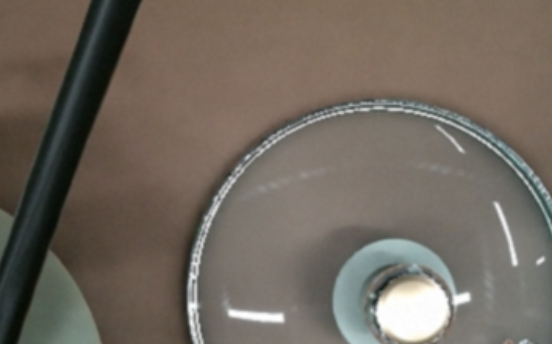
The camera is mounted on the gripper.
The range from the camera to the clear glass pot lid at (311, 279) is 30.6cm.
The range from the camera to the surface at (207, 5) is 34.5cm.
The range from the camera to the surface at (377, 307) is 27.8cm.
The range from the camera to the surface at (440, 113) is 34.4cm.
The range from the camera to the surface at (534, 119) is 35.7cm.
